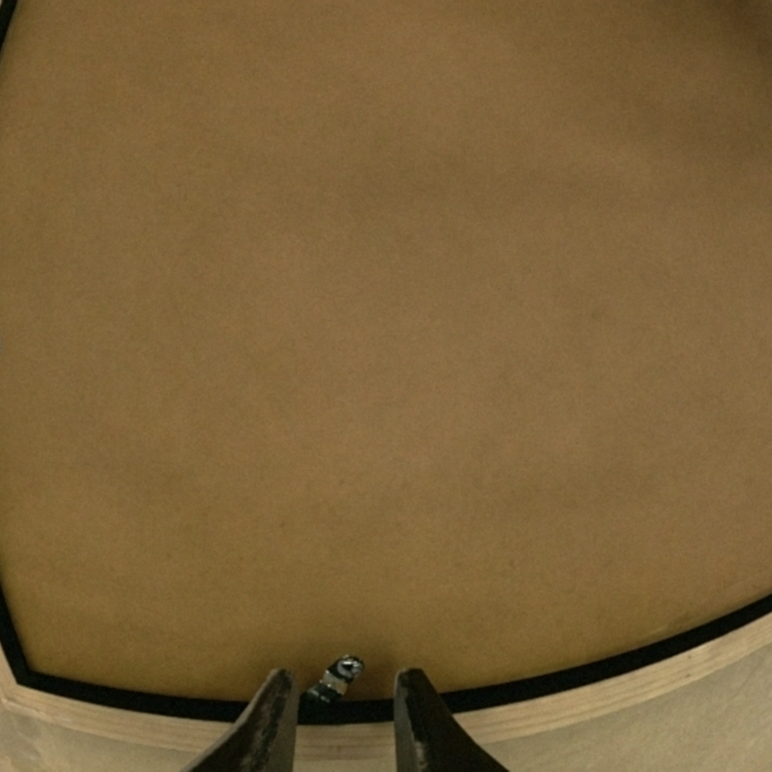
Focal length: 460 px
Which is closer to the manipulator's fingertips, the spot at pixel (x=520, y=493) or the spot at pixel (x=195, y=609)? Tell me briefly.
Go with the spot at pixel (x=195, y=609).
How far should I advance the hand so its fingertips are level with the spot at pixel (x=558, y=665)? Tell me briefly.
Approximately 10 mm.
Determine whether the gripper is lined up with the spot at pixel (x=558, y=665) to a tolerance of 33 mm. True or false?
false
